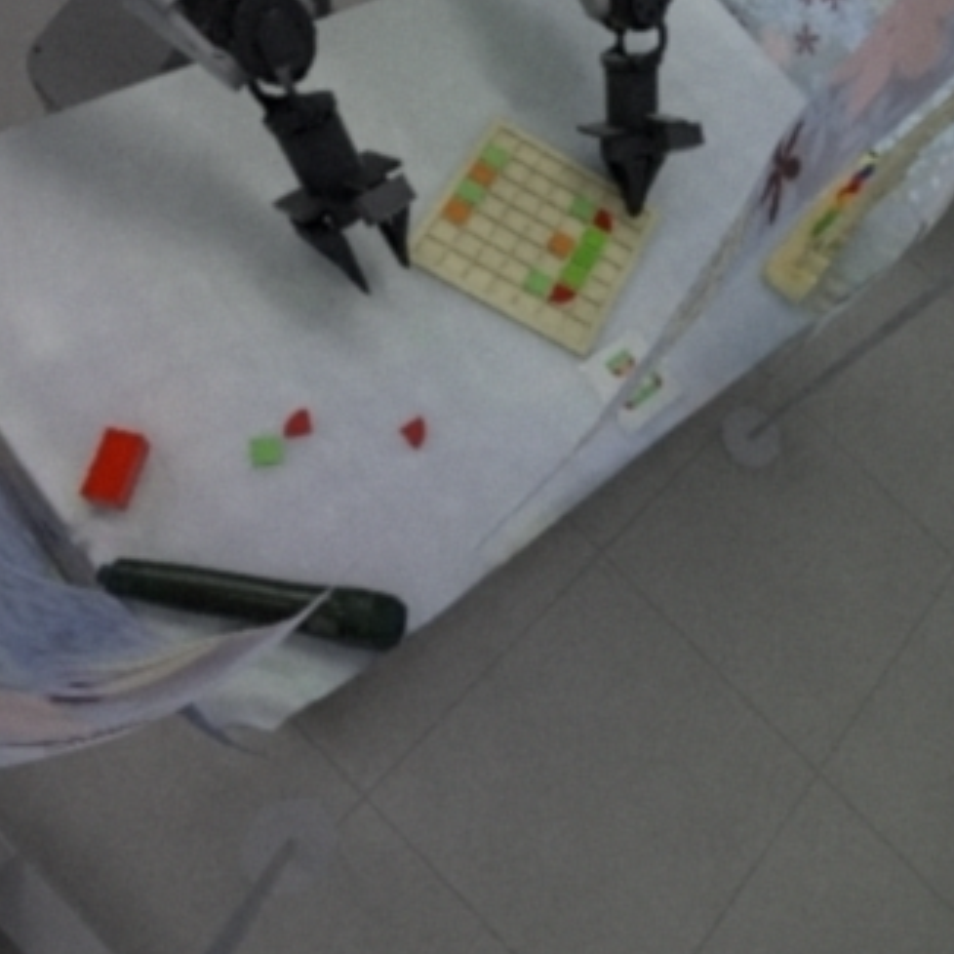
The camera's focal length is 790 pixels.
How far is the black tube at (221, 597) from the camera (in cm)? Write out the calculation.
Physical span ≈ 19.2 cm
Edges: (96, 581), (341, 614)
Span in pixels = √((341 - 96)² + (614 - 581)²) = 247 px
Distance = focal length · physical span / span in pixels = 790 · 19.2 / 247 = 61.4 cm
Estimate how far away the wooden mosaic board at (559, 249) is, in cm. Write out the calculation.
Physical span ≈ 21.6 cm
Edges: (448, 187), (622, 284)
Span in pixels = √((622 - 448)² + (284 - 187)²) = 199 px
Distance = focal length · physical span / span in pixels = 790 · 21.6 / 199 = 85.7 cm
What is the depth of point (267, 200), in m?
0.799
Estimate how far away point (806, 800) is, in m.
1.513
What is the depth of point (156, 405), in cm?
70.2
